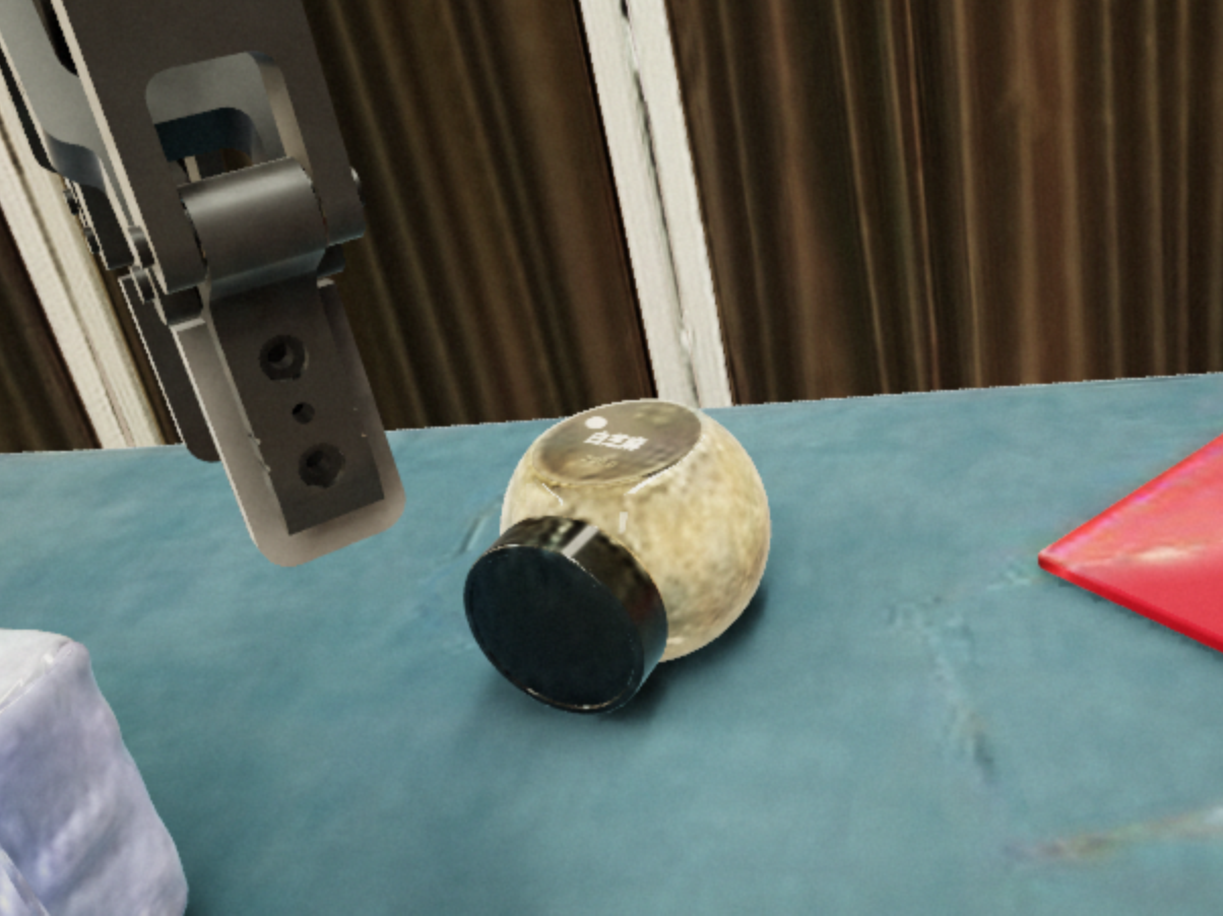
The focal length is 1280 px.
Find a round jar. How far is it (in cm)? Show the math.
Location: (665, 490)
Edges: (548, 429), (753, 594)
Size in the image = sqrt((753 - 548)^2 + (594 - 429)^2) = 263 px
Real size ≈ 9.2 cm
Depth = focal length * real size / size in the image = 1280 * 9.2 / 263 = 44.8 cm
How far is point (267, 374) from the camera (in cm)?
17.3
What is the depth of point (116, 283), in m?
1.020
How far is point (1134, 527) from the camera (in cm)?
45.4
